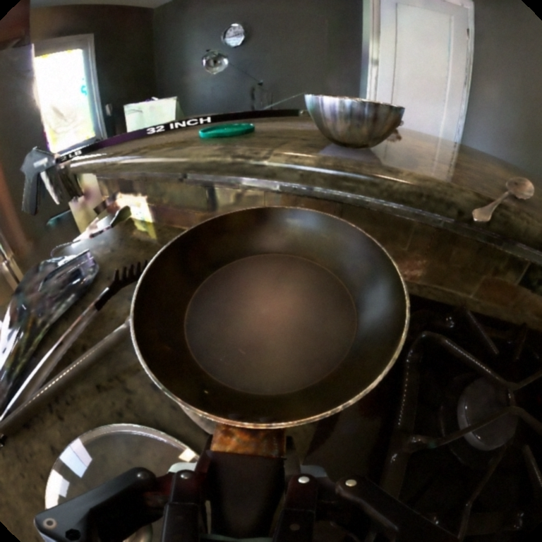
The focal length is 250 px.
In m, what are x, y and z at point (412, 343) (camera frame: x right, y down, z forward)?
(0.138, 0.070, 0.214)

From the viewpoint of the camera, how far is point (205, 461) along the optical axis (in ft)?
0.31

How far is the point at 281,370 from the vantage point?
16.5cm

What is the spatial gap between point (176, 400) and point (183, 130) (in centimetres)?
48.9

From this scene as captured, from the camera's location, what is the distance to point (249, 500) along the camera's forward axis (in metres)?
0.08

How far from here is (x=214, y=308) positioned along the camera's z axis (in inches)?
8.18

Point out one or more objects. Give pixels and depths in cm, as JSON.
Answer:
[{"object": "frying pan", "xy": [253, 361], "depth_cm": 17.2}, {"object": "stovetop grate", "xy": [454, 323], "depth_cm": 23.1}, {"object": "green lid", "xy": [232, 130], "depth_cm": 36.9}, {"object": "steel mixing bowl", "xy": [365, 115], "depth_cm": 21.0}, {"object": "shiny crumpled bag", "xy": [24, 316], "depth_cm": 24.3}, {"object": "metal spoon", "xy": [521, 188], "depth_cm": 19.5}]

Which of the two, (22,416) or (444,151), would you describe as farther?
(444,151)

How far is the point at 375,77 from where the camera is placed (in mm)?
1237

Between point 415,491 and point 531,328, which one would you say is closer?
point 415,491

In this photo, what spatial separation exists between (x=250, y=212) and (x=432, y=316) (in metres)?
0.23

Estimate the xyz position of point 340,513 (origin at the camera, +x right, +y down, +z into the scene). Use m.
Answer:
(0.028, 0.098, 0.067)

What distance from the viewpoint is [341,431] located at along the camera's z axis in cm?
18.7

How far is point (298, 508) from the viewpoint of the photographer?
61mm

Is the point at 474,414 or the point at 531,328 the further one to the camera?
the point at 531,328

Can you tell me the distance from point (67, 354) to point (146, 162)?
0.940 ft

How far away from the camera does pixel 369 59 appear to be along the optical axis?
3.816ft

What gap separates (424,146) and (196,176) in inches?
14.88
